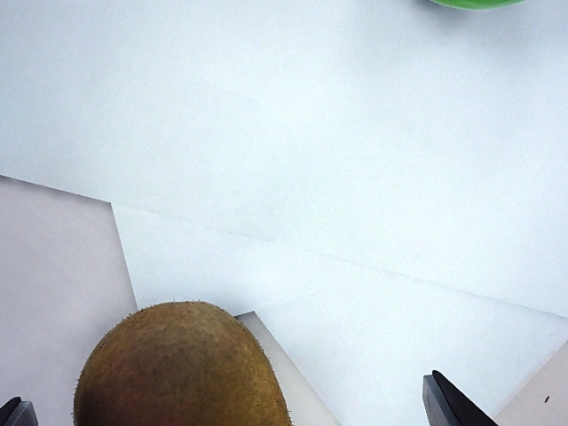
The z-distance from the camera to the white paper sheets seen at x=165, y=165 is 16.1 centimetres.
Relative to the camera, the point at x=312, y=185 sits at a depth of 17.0 centimetres.
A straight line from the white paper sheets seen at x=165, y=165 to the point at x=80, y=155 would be 2.9 centimetres long.
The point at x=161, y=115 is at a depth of 16.2 centimetres.
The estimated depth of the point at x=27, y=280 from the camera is 15.2 centimetres.
